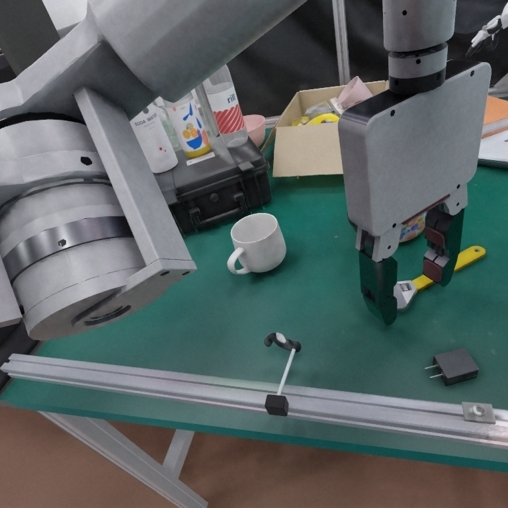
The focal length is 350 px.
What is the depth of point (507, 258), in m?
0.55
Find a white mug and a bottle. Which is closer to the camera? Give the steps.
White mug: pixel (254, 235), depth ≈ 68.7 cm
Bottle: pixel (181, 120), depth ≈ 76.1 cm
Depths: 68.7 < 76.1
Closer to the camera: white mug
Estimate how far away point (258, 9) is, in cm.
19.6
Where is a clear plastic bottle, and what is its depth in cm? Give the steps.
Position in the image: (220, 91)
Endpoints: (213, 111), (238, 103)
Size in the image = √((238 − 213)² + (111 − 103)²) = 26 px
True size ≈ 5.9 cm
Depth = focal length × true size ÷ size in the image = 350 × 5.9 ÷ 26 = 79.4 cm
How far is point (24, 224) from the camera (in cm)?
19.5
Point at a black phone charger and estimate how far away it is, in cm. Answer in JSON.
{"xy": [446, 363], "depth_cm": 42.7}
